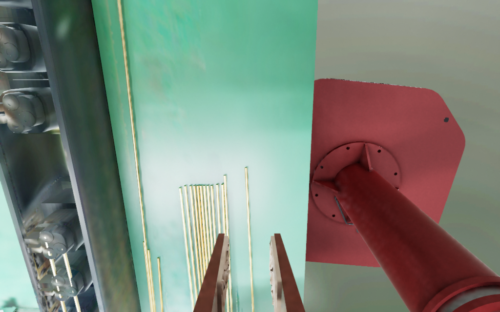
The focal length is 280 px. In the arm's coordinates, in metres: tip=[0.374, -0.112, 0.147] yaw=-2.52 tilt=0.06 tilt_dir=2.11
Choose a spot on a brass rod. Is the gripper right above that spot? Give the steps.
Brass rod: pixel (247, 214)
Where the gripper would land: (250, 176)
Error right in the picture ≈ -0.002 m
Error up in the picture ≈ -0.041 m
Picture right, in the arm's axes = (cos(yaw), sin(yaw)) = (cos(-2.52), sin(-2.52)) = (-0.813, -0.582)
Picture up, in the arm's axes = (-sin(yaw), cos(yaw)) = (0.582, -0.813)
Move = error right · picture right + error up · picture up = -0.002 · (-0.813, -0.582) + (-0.041) · (0.582, -0.813) = (-0.022, 0.034) m
Target = tip + move = (0.374, -0.112) + (-0.022, 0.034) = (0.352, -0.078) m
Length of the move = √((-0.022)² + 0.034²) = 0.040 m
Lined up (within 0.02 m)? 0.040 ≥ 0.02, so no
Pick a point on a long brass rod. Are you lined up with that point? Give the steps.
Long brass rod: pixel (140, 199)
Where the gripper would land: (250, 176)
Error right in the picture ≈ -0.107 m
Error up in the picture ≈ -0.023 m
Picture right, in the arm's axes = (cos(yaw), sin(yaw)) = (cos(-2.52), sin(-2.52)) = (-0.813, -0.582)
Picture up, in the arm's axes = (-sin(yaw), cos(yaw)) = (0.582, -0.813)
Move = error right · picture right + error up · picture up = -0.107 · (-0.813, -0.582) + (-0.023) · (0.582, -0.813) = (0.074, 0.081) m
Target = tip + move = (0.374, -0.112) + (0.074, 0.081) = (0.448, -0.031) m
Length of the move = √(0.074² + 0.081²) = 0.110 m
Lined up (within 0.02 m)? 0.110 ≥ 0.02, so no
